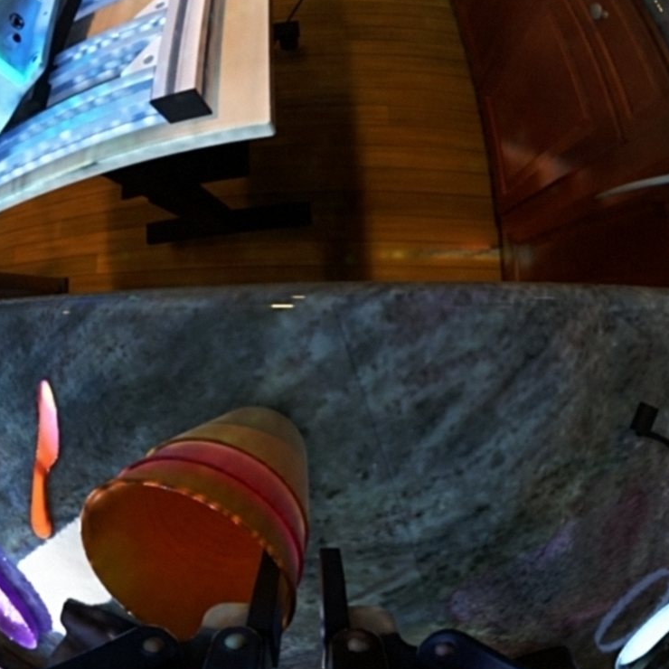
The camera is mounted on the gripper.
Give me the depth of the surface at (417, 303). 199 mm
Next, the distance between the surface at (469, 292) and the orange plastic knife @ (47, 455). 342 mm
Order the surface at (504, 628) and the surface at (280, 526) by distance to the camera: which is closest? the surface at (280, 526)
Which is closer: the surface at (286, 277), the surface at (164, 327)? the surface at (164, 327)
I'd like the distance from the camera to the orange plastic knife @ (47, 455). 214 mm
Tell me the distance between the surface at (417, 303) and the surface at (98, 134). 296 mm
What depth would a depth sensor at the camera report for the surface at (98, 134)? 223 mm
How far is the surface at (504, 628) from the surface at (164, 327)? 376 mm
